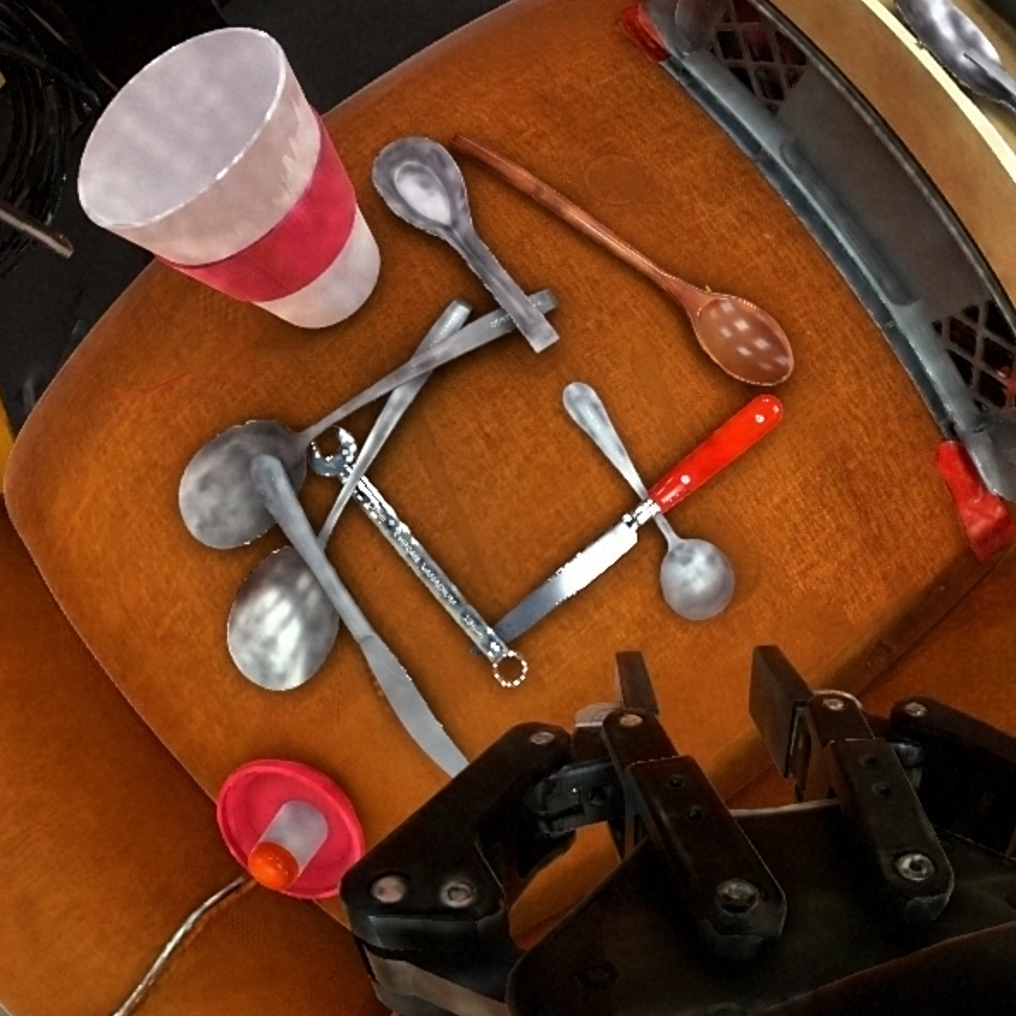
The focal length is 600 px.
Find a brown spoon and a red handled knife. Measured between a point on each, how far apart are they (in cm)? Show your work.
Brown spoon: pixel (743, 340), depth ~ 30.2 cm
Red handled knife: pixel (581, 574), depth ~ 31.1 cm
Difference across the image ~ 15.4 cm
Depth difference = 31.1 - 30.2 = 0.9 cm
Distance = sqrt(difference across the image**2 + depth difference**2) = sqrt(15.4**2 + 0.9**2) = 15.4 cm
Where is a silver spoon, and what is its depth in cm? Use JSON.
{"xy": [204, 503], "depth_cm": 29.2}
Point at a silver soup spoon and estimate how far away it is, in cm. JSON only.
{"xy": [415, 171], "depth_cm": 28.4}
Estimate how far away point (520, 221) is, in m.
0.294
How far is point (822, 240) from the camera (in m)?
0.300
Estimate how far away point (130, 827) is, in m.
0.288
